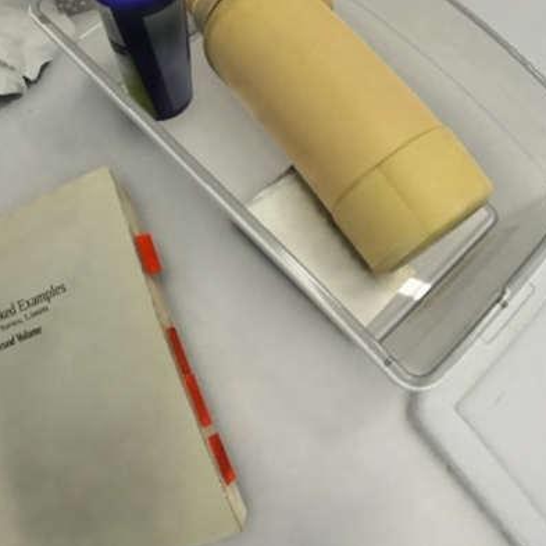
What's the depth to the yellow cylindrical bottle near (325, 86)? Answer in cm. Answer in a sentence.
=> The picture puts the yellow cylindrical bottle near (325, 86) at a depth of 25.2 centimeters.
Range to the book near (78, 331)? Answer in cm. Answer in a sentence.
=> The depth at the book near (78, 331) is 26.3 centimeters.
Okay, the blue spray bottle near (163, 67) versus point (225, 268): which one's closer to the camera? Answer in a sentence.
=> When the blue spray bottle near (163, 67) and point (225, 268) are compared by distance to the camera, the closer is the blue spray bottle near (163, 67).
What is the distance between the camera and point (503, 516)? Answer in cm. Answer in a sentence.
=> Along the camera's viewing axis, point (503, 516) is 26.6 centimeters out.
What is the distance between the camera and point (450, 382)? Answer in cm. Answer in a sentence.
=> The camera is separated from point (450, 382) by 28.8 centimeters.
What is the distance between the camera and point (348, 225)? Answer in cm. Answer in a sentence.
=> The depth at point (348, 225) is 27.1 centimeters.
